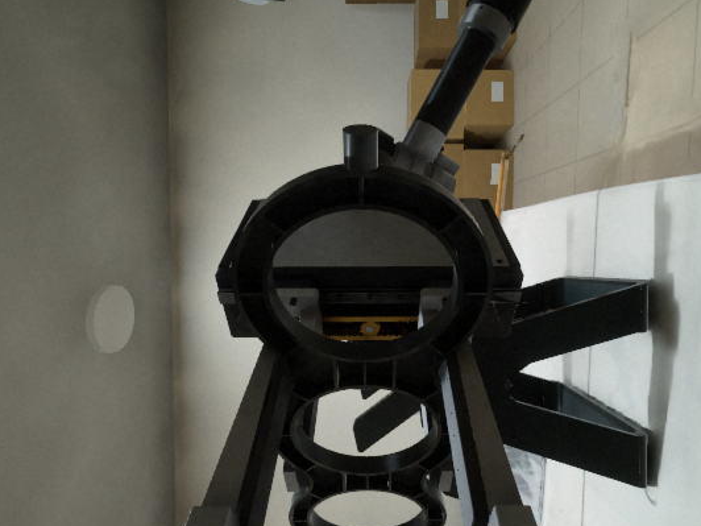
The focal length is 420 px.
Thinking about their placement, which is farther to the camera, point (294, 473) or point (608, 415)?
point (608, 415)

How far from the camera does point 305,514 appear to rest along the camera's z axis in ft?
0.539

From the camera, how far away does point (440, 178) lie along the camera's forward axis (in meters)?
0.389

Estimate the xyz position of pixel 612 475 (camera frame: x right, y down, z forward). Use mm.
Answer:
(284, 231, 440)

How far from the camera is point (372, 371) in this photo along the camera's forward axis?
0.393 feet

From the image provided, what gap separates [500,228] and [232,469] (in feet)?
0.646

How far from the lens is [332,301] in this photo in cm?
21.2

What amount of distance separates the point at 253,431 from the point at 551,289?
0.661m

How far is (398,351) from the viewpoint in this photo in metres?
0.111

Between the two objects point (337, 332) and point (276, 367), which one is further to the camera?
point (337, 332)

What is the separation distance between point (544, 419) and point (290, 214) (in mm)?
455

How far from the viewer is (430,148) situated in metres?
0.387

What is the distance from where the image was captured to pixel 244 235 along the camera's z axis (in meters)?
0.091

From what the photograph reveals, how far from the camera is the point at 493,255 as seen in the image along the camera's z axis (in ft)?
0.711

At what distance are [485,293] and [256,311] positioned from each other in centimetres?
5.7

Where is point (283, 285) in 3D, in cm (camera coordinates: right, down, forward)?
(-3.2, 1.1, 20.7)

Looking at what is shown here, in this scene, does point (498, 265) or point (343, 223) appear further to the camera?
point (343, 223)

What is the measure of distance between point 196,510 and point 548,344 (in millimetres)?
443

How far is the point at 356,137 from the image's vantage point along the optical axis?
78mm

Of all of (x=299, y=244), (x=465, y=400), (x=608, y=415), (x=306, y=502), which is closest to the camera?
(x=465, y=400)

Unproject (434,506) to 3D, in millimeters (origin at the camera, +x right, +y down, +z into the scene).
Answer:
(33, 95, 162)

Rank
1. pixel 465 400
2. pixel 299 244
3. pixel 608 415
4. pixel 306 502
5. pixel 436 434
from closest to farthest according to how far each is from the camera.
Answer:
pixel 465 400 < pixel 436 434 < pixel 306 502 < pixel 299 244 < pixel 608 415

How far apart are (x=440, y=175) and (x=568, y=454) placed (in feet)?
1.084
